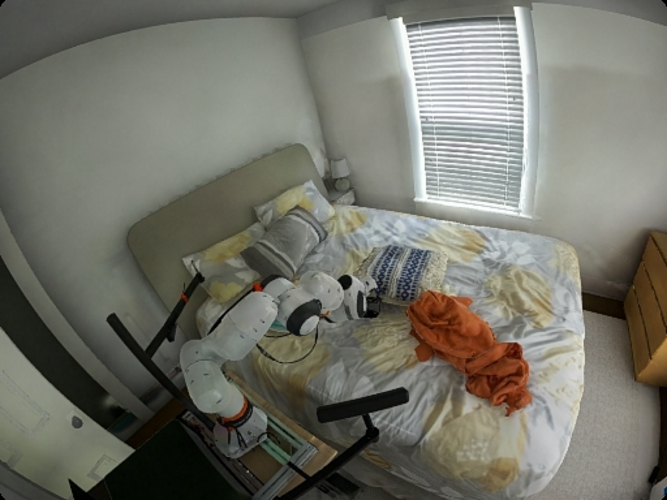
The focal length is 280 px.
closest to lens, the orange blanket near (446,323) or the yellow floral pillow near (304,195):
the orange blanket
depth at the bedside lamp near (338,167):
2.6 meters
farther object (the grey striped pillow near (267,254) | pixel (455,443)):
the grey striped pillow near (267,254)
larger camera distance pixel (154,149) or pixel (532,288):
pixel (154,149)
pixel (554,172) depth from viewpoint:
1.6 meters
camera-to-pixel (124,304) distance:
1.5 meters
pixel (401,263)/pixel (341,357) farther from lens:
pixel (401,263)
